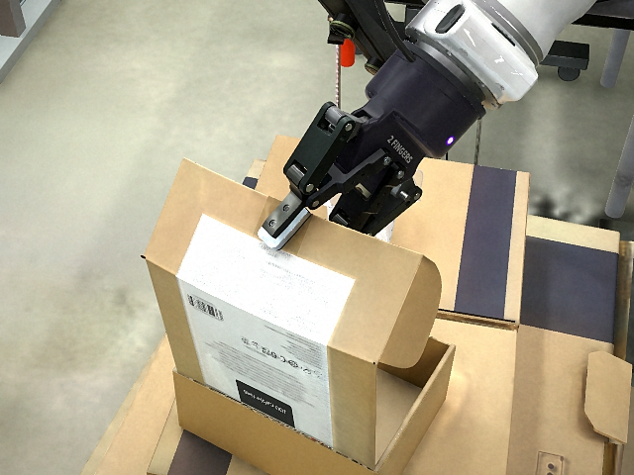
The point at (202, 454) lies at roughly 86.0 cm from the camera.
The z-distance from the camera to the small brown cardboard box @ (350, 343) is 64.2 cm.
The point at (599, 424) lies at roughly 101.0 cm from the camera.
